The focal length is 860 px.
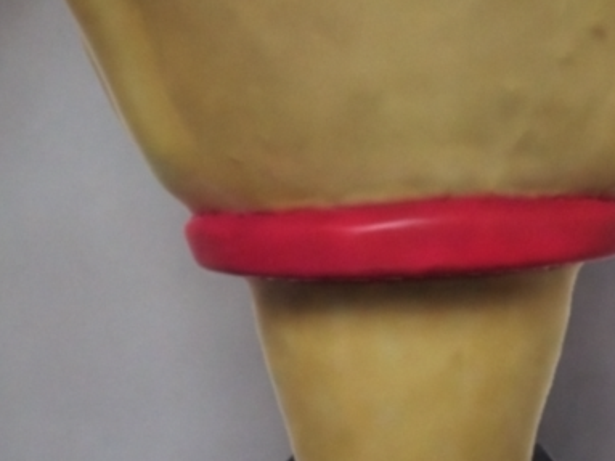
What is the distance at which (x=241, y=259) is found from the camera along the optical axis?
0.267 ft

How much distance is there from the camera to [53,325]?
0.599ft

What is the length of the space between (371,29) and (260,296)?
0.103 feet

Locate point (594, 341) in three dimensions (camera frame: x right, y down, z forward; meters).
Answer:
(0.061, 0.023, 0.176)

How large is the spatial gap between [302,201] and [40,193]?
0.118 m

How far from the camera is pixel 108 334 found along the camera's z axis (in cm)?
18.2

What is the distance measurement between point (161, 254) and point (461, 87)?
120mm

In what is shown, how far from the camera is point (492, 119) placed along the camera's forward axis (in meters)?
0.073

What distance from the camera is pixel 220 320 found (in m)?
0.181

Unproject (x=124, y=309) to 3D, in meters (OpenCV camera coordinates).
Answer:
(-0.037, 0.016, 0.182)

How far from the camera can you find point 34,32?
0.185m

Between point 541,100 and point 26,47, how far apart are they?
0.452 ft

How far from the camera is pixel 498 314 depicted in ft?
0.264

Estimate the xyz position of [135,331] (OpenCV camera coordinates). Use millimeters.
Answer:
(-35, 21, 182)

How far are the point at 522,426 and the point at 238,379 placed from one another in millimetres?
100

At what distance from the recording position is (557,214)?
7.7cm

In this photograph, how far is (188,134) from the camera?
83 millimetres
